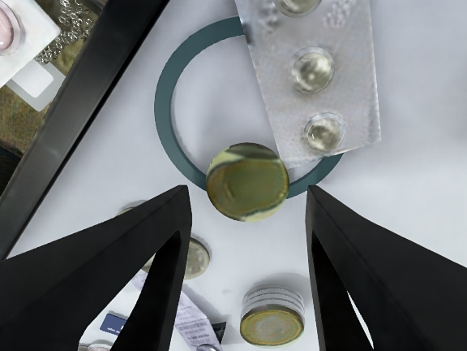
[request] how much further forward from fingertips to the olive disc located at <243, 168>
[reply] 6 millimeters
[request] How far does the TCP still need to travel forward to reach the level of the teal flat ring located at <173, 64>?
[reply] 8 millimeters
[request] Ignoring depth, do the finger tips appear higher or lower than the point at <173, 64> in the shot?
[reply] Lower
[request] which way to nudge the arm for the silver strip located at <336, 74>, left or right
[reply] Right
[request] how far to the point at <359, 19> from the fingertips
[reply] 60 millimeters
